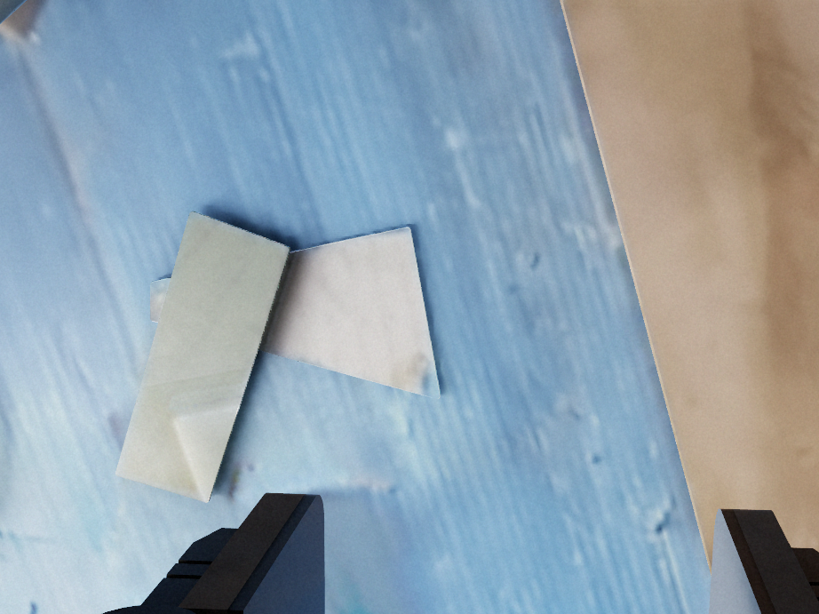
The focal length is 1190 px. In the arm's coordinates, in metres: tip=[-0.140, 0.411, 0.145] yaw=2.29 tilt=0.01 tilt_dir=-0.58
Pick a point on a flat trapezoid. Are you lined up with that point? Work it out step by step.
Flat trapezoid: at (323, 326)
Where the gripper would land: (545, 339)
Offset right in the image ~ -0.054 m
Offset up in the image ~ 0.002 m
Image right, in the arm's axes = (cos(yaw), sin(yaw)) = (cos(2.29), sin(2.29)) = (-0.659, 0.752)
Image up, in the arm's axes = (-sin(yaw), cos(yaw)) = (-0.752, -0.659)
Move = offset right * image right + offset up * image up = -0.054 * (-0.659, 0.752) + 0.002 * (-0.752, -0.659) = (0.034, -0.042) m
New position = tip + move = (-0.140, 0.411) + (0.034, -0.042) = (-0.106, 0.369) m
Distance to move = sqrt(0.034**2 + (-0.042)**2) = 0.054 m
Lined up (within 0.02 m)? 0.054 >= 0.02, so no
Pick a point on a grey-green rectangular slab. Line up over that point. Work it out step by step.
Grey-green rectangular slab: at (158, 451)
Where the gripper would land: (545, 339)
Offset right in the image ~ -0.095 m
Offset up in the image ~ -0.031 m
Image right, in the arm's axes = (cos(yaw), sin(yaw)) = (cos(2.29), sin(2.29)) = (-0.659, 0.752)
Image up, in the arm's axes = (-sin(yaw), cos(yaw)) = (-0.752, -0.659)
Move = offset right * image right + offset up * image up = -0.095 * (-0.659, 0.752) + (-0.031) * (-0.752, -0.659) = (0.086, -0.051) m
New position = tip + move = (-0.140, 0.411) + (0.086, -0.051) = (-0.054, 0.360) m
Distance to move = sqrt(0.086**2 + (-0.051)**2) = 0.100 m
Lined up before moving (within 0.02 m)? 0.100 >= 0.02, so no
